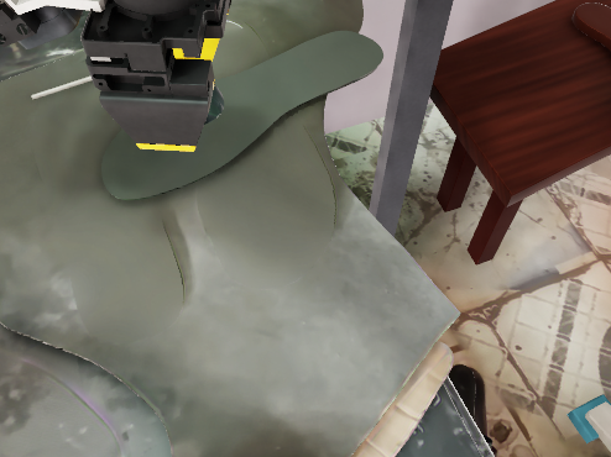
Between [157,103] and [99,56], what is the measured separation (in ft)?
0.124

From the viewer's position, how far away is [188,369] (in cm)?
40.1

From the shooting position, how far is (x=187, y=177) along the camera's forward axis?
1.565ft

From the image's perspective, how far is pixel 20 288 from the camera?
43.1 cm

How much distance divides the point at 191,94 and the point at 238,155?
0.452 feet

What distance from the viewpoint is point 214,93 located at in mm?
432

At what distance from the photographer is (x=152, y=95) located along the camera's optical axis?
0.362 m

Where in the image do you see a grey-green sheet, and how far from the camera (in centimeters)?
[294,297], 43.1 centimeters

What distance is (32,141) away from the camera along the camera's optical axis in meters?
0.501

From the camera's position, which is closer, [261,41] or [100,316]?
[100,316]

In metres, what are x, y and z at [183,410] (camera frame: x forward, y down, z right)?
(0.387, 0.110, -0.074)

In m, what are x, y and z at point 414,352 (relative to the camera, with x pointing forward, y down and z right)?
(0.411, 0.079, 0.069)

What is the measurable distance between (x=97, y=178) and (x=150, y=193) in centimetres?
4.7

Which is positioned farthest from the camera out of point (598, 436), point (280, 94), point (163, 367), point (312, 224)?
point (598, 436)

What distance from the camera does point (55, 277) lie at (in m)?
0.436

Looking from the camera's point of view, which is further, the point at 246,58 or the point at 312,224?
the point at 246,58

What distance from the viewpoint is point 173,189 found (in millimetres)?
476

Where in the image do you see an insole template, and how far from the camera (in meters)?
(350,50), 0.552 meters

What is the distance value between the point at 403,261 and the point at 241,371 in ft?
0.439
